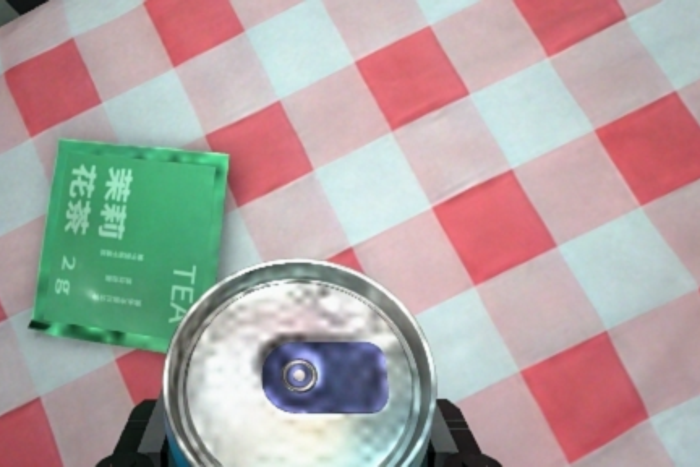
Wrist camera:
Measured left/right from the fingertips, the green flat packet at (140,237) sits 2.8 inches to the left.
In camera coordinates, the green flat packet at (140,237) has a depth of 12.4 inches.
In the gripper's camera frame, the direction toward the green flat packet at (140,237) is up.
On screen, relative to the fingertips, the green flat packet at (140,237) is higher.
